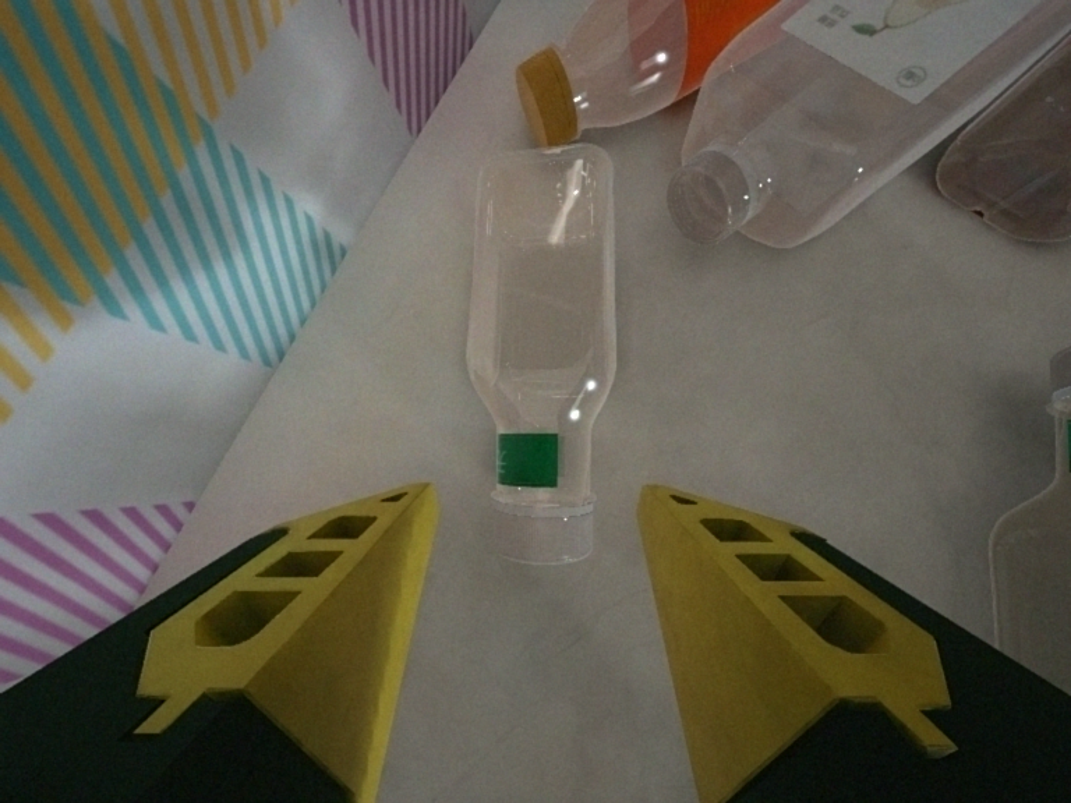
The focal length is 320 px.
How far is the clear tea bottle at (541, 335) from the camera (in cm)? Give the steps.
True size ≈ 14.1 cm
Opposite edges: (541, 147), (541, 517)
Apparent size = 517 - 147 = 370 px
Distance = focal length × true size / apparent size = 320 × 14.1 / 370 = 12.2 cm
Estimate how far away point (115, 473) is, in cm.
15.1
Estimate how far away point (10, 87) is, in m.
0.10
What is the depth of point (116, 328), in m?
0.13
